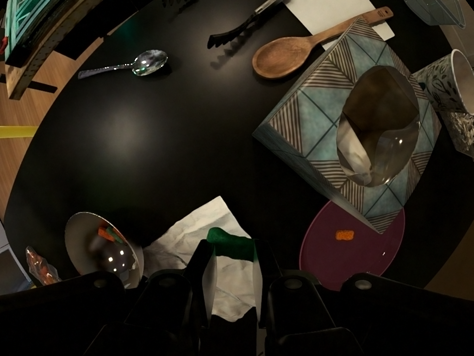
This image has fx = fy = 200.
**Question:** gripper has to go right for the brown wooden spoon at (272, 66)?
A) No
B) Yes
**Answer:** B) Yes

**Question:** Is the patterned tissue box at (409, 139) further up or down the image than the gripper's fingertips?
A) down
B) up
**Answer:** B) up

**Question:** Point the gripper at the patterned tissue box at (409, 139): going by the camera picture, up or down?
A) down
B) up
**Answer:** B) up

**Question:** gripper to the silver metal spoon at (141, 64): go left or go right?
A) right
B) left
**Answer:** B) left

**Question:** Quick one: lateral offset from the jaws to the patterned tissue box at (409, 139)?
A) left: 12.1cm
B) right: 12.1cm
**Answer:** B) right: 12.1cm

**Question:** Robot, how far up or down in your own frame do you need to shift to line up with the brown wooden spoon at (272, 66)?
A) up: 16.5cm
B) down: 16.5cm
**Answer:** A) up: 16.5cm

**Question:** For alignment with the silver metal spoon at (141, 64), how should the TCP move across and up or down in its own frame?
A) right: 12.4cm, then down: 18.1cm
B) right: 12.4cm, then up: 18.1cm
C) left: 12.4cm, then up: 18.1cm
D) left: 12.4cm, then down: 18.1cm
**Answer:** C) left: 12.4cm, then up: 18.1cm

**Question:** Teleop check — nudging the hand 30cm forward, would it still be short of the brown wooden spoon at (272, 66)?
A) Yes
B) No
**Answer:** B) No

